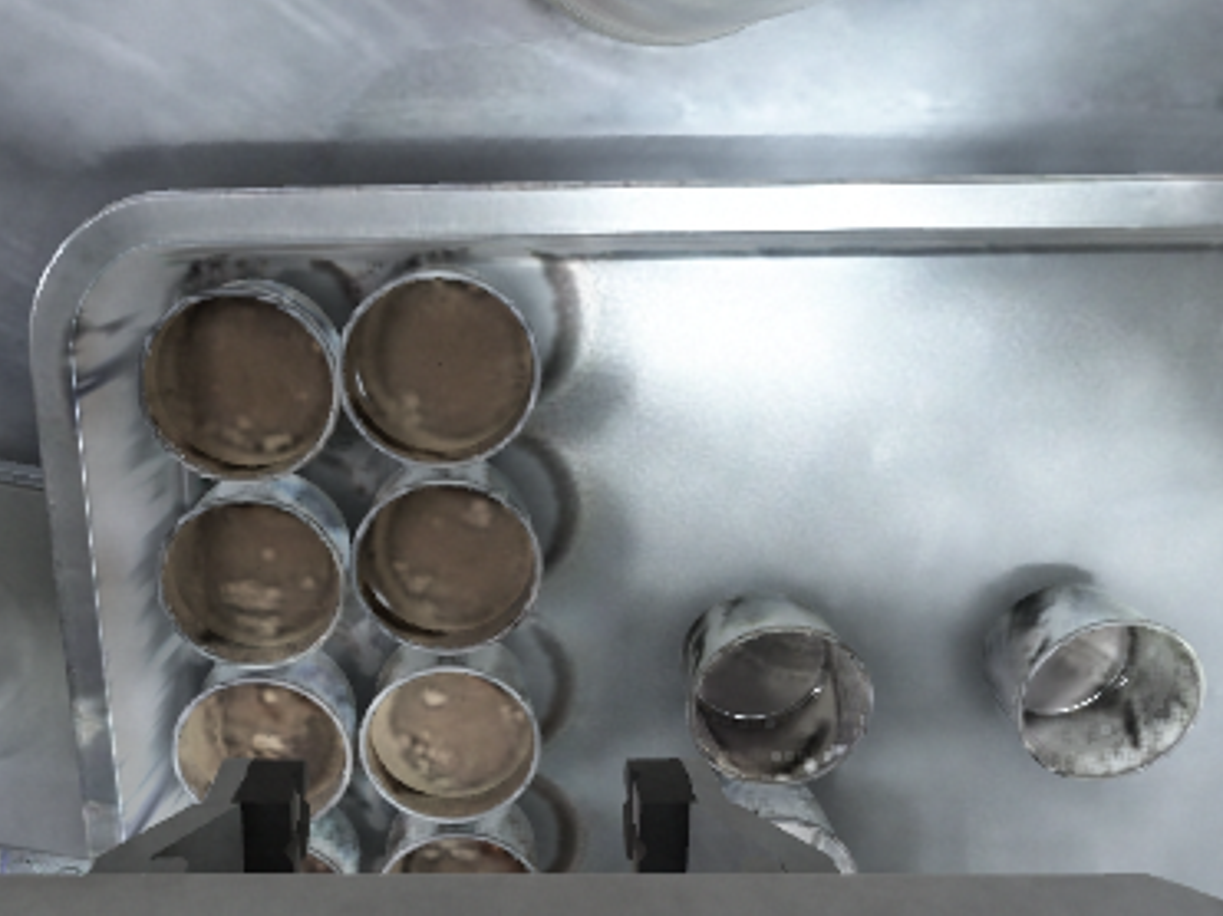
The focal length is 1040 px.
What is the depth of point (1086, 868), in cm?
28.3
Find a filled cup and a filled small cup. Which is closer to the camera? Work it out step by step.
Filled cup: at (456, 710), depth: about 25.2 cm
Filled small cup: at (265, 410), depth: about 22.8 cm
Comparison: 22.8 < 25.2
Closer to the camera: filled small cup
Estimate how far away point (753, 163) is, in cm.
22.9
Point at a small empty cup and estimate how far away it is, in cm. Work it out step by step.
Location: (1096, 650)
Opposite edges: (1025, 745), (1152, 619)
Size in the image = sqrt((1152 - 1025)^2 + (745 - 619)^2) = 179 px
Physical size: about 4.3 cm
Distance = focal length * physical size / size in the image = 1040 * 4.3 / 179 = 25.0 cm
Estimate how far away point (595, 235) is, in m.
0.19
